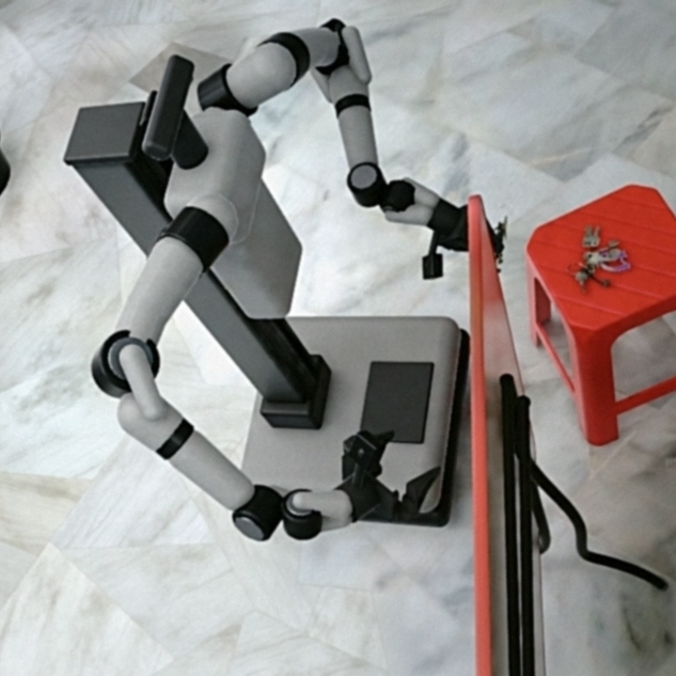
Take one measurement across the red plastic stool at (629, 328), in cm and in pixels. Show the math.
Physical size ≈ 45.1 cm
Endpoints: (579, 207), (659, 397)
Size in pixels = √((659 − 579)² + (397 − 207)²) = 206 px
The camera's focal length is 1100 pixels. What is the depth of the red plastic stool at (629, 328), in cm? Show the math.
Depth = focal length × physical size ÷ size in pixels = 1100 × 45.1 ÷ 206 = 240.8 cm
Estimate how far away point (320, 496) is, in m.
1.533
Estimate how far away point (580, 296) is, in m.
2.178
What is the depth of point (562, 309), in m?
2.182
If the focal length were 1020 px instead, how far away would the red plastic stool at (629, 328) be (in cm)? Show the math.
Depth = focal length × physical size ÷ size in pixels = 1020 × 45.1 ÷ 206 = 223.3 cm
